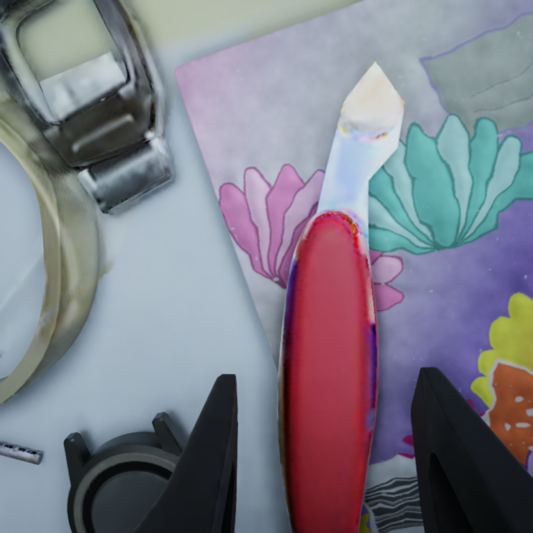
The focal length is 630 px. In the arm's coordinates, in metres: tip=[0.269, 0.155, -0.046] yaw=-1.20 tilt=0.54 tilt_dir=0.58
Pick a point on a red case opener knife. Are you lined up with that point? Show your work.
Red case opener knife: pixel (318, 295)
Spot straight below the gripper: (326, 366)
Offset right in the picture: about -0.001 m
Offset up in the picture: about 0.016 m
Picture right, in the arm's axes = (cos(yaw), sin(yaw)) = (cos(-1.20), sin(-1.20)) = (0.362, -0.932)
Picture up, in the arm's axes = (-sin(yaw), cos(yaw)) = (0.932, 0.362)
Move = offset right * picture right + offset up * picture up = -0.001 * (0.362, -0.932) + 0.016 * (0.932, 0.362) = (0.015, 0.007) m
New position = tip + move = (0.269, 0.155) + (0.015, 0.007) = (0.284, 0.162) m
Distance to move = sqrt(0.015^2 + 0.007^2) = 0.017 m
Lined up (within 0.02 m)? 0.017 < 0.02, so yes
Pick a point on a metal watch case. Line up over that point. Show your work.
Metal watch case: pixel (101, 96)
Spot straight below the gripper: (326, 366)
Offset right in the picture: about -0.053 m
Offset up in the picture: about 0.058 m
Picture right, in the arm's axes = (cos(yaw), sin(yaw)) = (cos(-1.20), sin(-1.20)) = (0.362, -0.932)
Picture up, in the arm's axes = (-sin(yaw), cos(yaw)) = (0.932, 0.362)
Move = offset right * picture right + offset up * picture up = -0.053 * (0.362, -0.932) + 0.058 * (0.932, 0.362) = (0.035, 0.070) m
New position = tip + move = (0.269, 0.155) + (0.035, 0.070) = (0.304, 0.225) m
Distance to move = sqrt(0.035^2 + 0.070^2) = 0.078 m
Lined up before the move (within 0.02 m)? 0.078 >= 0.02, so no
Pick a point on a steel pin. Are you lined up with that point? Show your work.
Steel pin: pixel (3, 448)
Spot straight below the gripper: (326, 366)
Offset right in the picture: about -0.086 m
Offset up in the picture: about -0.033 m
Picture right, in the arm's axes = (cos(yaw), sin(yaw)) = (cos(-1.20), sin(-1.20)) = (0.362, -0.932)
Picture up, in the arm's axes = (-sin(yaw), cos(yaw)) = (0.932, 0.362)
Move = offset right * picture right + offset up * picture up = -0.086 * (0.362, -0.932) + (-0.033) * (0.932, 0.362) = (-0.062, 0.068) m
New position = tip + move = (0.269, 0.155) + (-0.062, 0.068) = (0.207, 0.223) m
Distance to move = sqrt((-0.062)^2 + 0.068^2) = 0.092 m
Lined up (within 0.02 m)? 0.092 >= 0.02, so no
